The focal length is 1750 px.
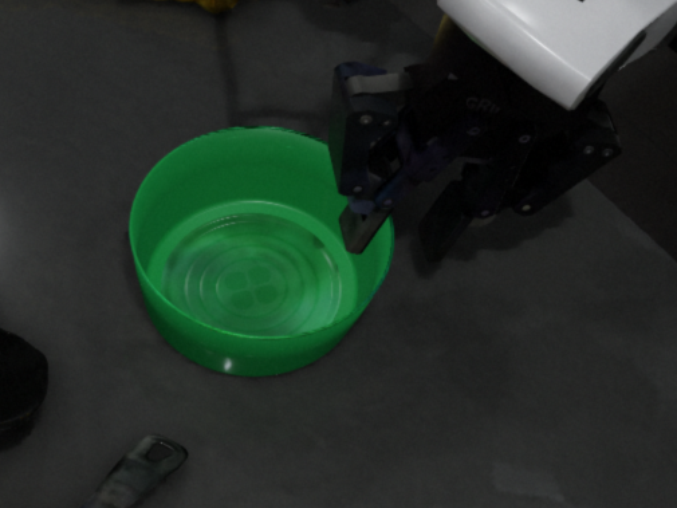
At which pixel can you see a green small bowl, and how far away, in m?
[235, 256], 0.836 m

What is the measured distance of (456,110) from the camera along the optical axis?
72.6cm

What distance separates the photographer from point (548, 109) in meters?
0.703

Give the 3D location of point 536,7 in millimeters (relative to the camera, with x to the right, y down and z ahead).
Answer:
(70, -87, 615)

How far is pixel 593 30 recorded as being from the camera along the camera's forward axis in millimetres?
618

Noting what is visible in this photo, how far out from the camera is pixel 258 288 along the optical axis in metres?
0.827

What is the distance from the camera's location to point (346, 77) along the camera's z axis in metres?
0.719

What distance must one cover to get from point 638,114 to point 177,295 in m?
1.427

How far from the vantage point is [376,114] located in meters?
0.712

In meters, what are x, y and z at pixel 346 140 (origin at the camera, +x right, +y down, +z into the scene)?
(0.003, -0.047, 0.723)

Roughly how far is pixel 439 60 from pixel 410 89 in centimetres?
1.7

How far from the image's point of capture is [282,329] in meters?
0.816

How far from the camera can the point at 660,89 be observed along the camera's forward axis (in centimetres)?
219.0
